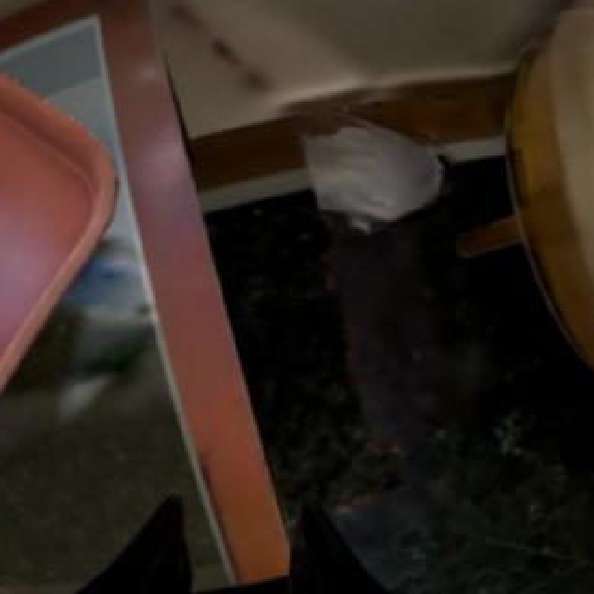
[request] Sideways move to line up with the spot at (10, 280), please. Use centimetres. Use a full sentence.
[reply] The lateral shift required before the jaws line up with the spot at (10, 280) is 17.1 cm left.
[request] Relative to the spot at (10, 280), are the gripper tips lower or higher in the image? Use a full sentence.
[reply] The gripper tips are lower in the image.
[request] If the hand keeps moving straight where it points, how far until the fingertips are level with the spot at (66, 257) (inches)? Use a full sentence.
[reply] The approach-axis offset between the TCP and the spot at (66, 257) is 8.1 in.
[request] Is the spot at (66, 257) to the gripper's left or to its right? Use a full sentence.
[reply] The side of the gripper that the spot at (66, 257) is on is the left.
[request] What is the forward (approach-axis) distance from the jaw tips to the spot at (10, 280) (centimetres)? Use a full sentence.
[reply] The forward distance from the fingertips along the approach axis to the spot at (10, 280) is 20.2 cm.
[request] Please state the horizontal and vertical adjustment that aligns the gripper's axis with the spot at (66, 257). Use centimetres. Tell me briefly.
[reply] It's 12.4 cm left and 1.2 cm up.
